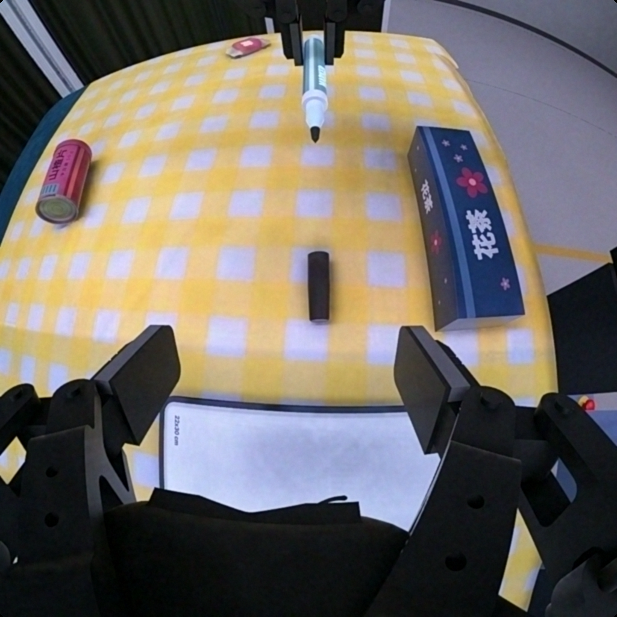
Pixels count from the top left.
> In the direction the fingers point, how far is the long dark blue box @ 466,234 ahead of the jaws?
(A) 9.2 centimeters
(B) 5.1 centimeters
(A) 9.2 centimeters
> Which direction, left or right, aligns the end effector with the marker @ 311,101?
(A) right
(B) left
(A) right
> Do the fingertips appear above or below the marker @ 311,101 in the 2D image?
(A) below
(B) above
(A) below
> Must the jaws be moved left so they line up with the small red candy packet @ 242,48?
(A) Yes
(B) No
(A) Yes
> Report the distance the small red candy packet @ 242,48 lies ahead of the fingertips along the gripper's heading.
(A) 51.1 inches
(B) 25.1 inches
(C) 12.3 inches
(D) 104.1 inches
(C) 12.3 inches
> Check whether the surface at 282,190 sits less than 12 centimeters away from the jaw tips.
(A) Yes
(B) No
(B) No
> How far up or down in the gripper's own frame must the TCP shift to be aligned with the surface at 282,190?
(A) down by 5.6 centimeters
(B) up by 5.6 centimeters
(B) up by 5.6 centimeters
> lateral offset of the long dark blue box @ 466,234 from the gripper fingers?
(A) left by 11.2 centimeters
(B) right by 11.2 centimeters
(B) right by 11.2 centimeters
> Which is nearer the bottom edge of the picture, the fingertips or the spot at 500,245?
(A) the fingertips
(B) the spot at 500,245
(A) the fingertips
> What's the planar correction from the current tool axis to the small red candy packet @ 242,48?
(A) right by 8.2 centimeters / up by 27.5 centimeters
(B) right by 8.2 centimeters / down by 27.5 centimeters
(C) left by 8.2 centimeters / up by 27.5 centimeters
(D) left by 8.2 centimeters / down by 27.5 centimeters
(C) left by 8.2 centimeters / up by 27.5 centimeters
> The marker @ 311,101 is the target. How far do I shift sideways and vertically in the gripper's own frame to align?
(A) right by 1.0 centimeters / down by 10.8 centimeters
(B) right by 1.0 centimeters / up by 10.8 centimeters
(B) right by 1.0 centimeters / up by 10.8 centimeters
